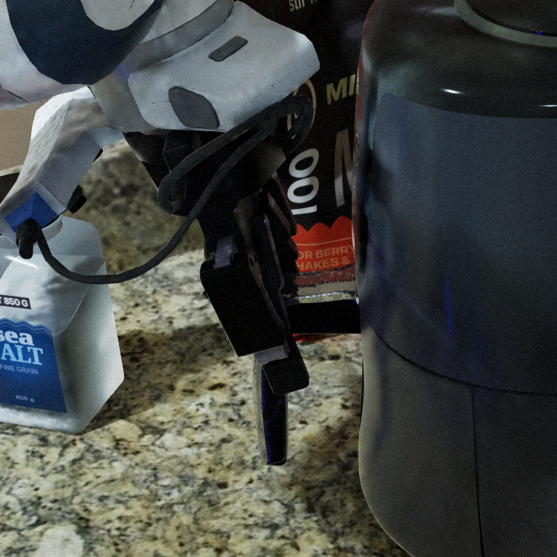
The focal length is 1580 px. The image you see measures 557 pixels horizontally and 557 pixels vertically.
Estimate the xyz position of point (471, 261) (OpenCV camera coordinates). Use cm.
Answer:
(9.4, -0.8, 77.0)

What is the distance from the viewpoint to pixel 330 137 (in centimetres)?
110.7

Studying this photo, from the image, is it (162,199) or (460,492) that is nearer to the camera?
(162,199)

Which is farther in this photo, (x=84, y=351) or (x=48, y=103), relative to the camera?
(x=84, y=351)

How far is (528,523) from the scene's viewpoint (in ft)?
2.696

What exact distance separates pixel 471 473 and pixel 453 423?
30 millimetres

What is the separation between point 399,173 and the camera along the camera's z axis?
78.5cm

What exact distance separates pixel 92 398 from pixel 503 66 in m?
0.450

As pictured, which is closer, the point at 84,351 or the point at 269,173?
the point at 269,173

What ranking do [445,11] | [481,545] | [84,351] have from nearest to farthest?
[445,11] < [481,545] < [84,351]

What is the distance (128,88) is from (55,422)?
347mm

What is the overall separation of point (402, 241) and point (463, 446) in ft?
0.366

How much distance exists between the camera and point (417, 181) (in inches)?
30.55

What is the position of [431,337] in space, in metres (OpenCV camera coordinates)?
(0.078, 0.030, 0.800)

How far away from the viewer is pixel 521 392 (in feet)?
2.585

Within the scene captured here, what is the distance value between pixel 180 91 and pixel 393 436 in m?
0.225

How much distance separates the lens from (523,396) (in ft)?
2.581

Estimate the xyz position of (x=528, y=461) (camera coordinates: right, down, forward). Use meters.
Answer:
(0.127, 0.093, 0.803)

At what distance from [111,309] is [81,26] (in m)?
0.424

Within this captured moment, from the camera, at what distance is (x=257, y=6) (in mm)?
1053

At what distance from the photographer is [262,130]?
78.0 cm

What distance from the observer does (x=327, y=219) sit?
1.102 m

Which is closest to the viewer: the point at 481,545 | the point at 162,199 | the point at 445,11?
the point at 162,199
